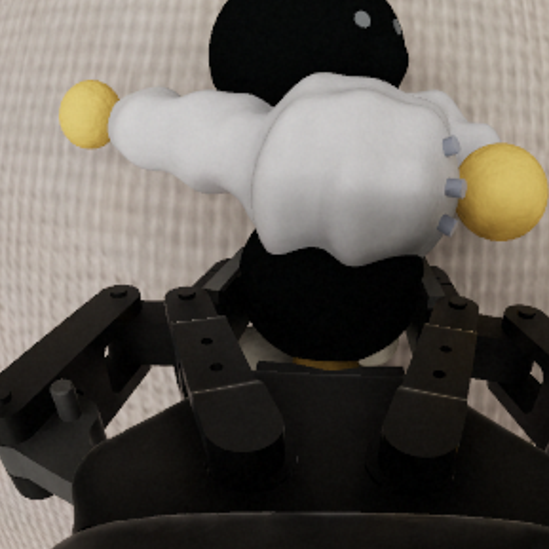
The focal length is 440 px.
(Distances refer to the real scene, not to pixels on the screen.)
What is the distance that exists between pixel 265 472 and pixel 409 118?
9.2cm

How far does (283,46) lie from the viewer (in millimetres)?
119

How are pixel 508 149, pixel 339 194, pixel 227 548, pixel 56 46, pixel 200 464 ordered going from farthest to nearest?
pixel 56 46
pixel 508 149
pixel 339 194
pixel 200 464
pixel 227 548

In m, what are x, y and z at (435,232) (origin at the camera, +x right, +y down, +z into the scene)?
(0.048, -0.012, 0.124)

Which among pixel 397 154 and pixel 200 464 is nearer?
pixel 200 464

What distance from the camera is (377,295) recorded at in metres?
0.115

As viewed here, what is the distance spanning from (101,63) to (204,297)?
15.3 cm

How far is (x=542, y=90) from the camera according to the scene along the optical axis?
0.173m

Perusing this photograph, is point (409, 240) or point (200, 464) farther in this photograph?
point (409, 240)

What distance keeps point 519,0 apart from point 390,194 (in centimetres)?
16.7

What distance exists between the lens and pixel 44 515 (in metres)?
0.229

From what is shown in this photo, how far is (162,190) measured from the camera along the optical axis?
0.648 ft

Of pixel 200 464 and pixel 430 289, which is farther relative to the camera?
pixel 430 289

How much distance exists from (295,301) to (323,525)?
0.087 m

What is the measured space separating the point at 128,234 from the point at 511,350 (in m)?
0.168

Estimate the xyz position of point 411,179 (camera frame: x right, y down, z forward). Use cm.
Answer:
(3.3, -2.3, 10.1)

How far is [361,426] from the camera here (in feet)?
0.243

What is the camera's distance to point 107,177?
0.200 m

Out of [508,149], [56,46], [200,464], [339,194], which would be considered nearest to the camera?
[200,464]

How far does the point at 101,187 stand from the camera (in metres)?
0.201

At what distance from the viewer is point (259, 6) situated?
119mm

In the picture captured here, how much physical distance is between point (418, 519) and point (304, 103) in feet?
0.319

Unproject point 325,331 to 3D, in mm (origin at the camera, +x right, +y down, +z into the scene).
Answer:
(13, 15, 116)
